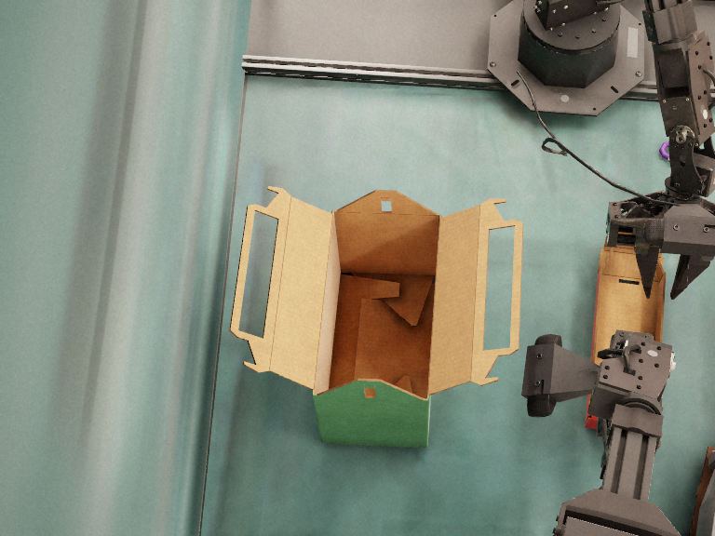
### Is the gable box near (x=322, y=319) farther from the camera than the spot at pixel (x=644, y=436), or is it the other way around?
The gable box near (x=322, y=319)

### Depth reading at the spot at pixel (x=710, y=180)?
4.7 feet

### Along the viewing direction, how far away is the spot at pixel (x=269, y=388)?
5.1 feet

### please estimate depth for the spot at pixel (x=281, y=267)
4.6 feet

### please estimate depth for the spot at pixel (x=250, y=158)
5.6 feet

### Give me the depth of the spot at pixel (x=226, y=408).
5.1 feet

